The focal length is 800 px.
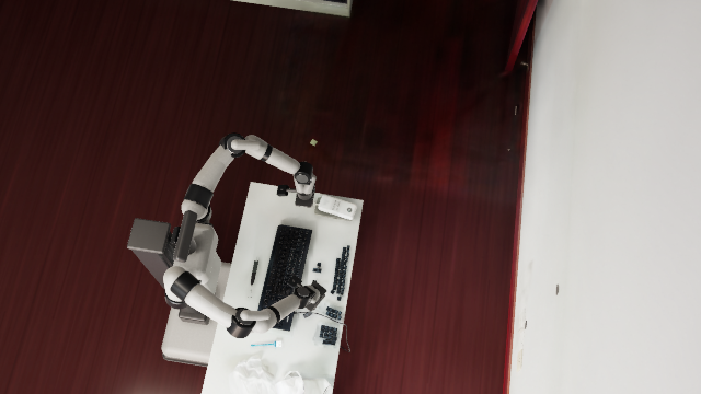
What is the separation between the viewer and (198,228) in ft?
9.218

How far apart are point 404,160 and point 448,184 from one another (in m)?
0.262

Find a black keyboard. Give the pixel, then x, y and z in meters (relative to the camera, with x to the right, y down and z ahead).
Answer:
(273, 284), at (-0.306, 0.345, 3.160)

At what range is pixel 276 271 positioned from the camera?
3.184m

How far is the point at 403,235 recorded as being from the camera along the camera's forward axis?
158.92 inches

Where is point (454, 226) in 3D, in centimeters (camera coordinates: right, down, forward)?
(52.6, 14.8, 405.8)

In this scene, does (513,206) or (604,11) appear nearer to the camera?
(604,11)

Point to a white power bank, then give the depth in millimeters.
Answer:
(331, 207), 3260 millimeters

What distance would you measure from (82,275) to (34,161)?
2.290 ft

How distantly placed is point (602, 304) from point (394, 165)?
195.8cm

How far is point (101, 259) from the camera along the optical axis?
3979 mm

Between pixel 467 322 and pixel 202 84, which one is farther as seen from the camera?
pixel 202 84

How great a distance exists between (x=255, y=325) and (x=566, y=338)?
1.059 metres

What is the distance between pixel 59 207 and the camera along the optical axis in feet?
13.387

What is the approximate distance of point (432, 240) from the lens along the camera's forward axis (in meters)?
4.029

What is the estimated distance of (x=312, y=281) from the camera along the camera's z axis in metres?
3.177

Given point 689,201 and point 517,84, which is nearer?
point 689,201

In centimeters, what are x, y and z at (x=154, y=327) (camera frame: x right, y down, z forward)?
(-94.4, 63.2, 385.4)

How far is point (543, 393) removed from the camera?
295.5cm
